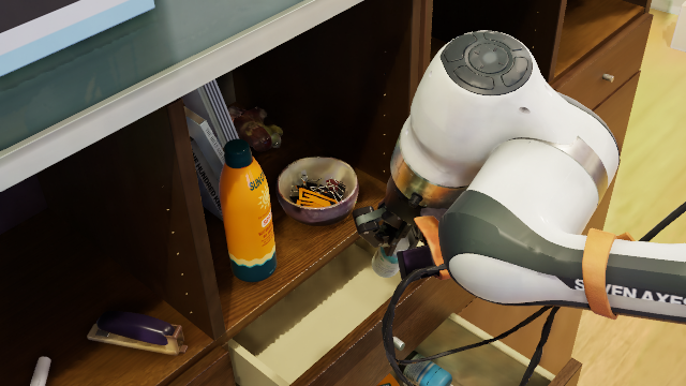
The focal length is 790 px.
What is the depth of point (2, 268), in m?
1.024
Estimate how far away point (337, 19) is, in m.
1.036
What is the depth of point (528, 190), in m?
0.598
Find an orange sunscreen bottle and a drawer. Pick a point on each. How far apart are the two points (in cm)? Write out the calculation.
Orange sunscreen bottle: at (241, 229), depth ≈ 93.3 cm
Drawer: at (590, 82), depth ≈ 142.5 cm
Gap in the image plane ≈ 61.2 cm
Depth gap = 142.5 - 93.3 = 49.2 cm
Straight-line distance = sqrt(gap in the image plane^2 + depth gap^2) = sqrt(61.2^2 + 49.2^2) = 78.5 cm
